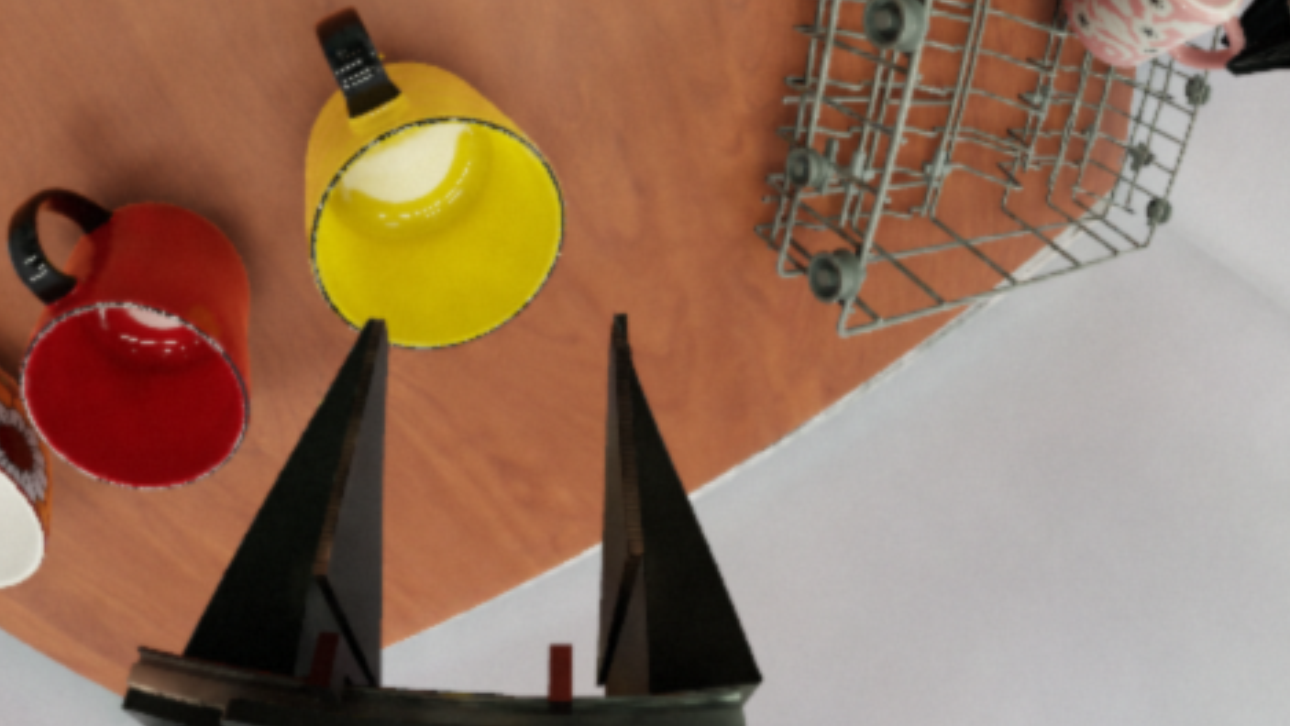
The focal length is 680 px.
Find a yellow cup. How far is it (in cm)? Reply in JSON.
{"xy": [435, 257], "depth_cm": 28.5}
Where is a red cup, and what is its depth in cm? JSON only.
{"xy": [133, 301], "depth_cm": 18.8}
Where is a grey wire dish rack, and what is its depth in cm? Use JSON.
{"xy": [898, 15], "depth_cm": 23.6}
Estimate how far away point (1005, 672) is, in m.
0.360
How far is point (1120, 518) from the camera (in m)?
0.398
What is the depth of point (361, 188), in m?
0.283
